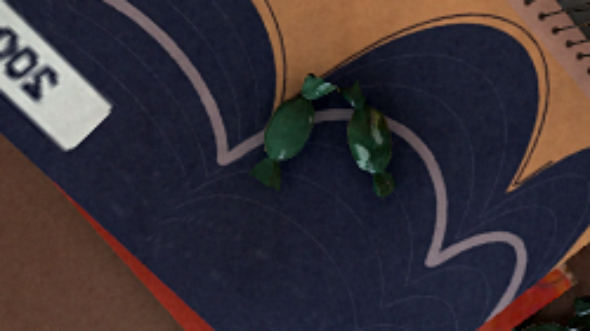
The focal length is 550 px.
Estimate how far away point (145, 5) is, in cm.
21.4
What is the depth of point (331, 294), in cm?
23.7
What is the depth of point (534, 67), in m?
0.229
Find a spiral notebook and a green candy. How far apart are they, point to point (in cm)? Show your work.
Spiral notebook: at (164, 27), depth ≈ 21.5 cm
Green candy: at (279, 138), depth ≈ 21.3 cm
Gap in the image plane ≈ 6.3 cm
Depth gap = 21.5 - 21.3 = 0.2 cm
Distance = √(gap in the image plane² + depth gap²) = √(6.3² + 0.2²) = 6.3 cm
